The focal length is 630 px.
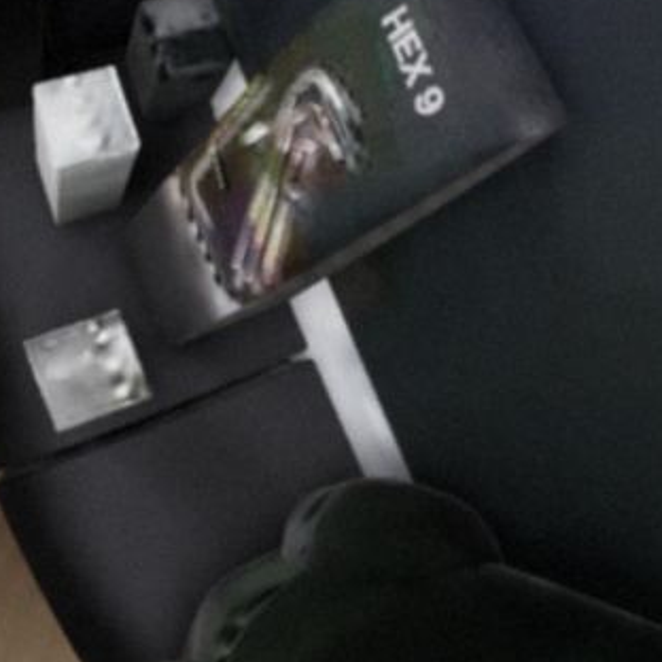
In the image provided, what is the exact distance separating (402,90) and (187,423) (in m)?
0.301

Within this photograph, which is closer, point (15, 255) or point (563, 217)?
point (563, 217)

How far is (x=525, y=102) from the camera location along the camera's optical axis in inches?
7.70

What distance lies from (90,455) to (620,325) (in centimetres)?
34.5

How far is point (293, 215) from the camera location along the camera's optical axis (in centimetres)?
29.2

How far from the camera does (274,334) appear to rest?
478 mm

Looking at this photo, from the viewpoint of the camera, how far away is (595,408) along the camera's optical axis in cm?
25.7

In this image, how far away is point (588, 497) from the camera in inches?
11.14

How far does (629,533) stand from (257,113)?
26.9cm

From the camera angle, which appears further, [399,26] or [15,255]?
[15,255]

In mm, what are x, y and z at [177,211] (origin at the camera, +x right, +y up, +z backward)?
(-94, 71, -370)

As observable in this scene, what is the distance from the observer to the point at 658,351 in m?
0.216

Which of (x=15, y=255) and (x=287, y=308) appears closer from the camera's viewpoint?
(x=15, y=255)

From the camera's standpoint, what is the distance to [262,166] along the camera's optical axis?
0.288 meters

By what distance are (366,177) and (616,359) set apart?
127mm

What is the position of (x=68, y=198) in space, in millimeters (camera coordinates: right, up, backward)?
(-166, 78, -367)

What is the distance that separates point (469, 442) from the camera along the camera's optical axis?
353 millimetres
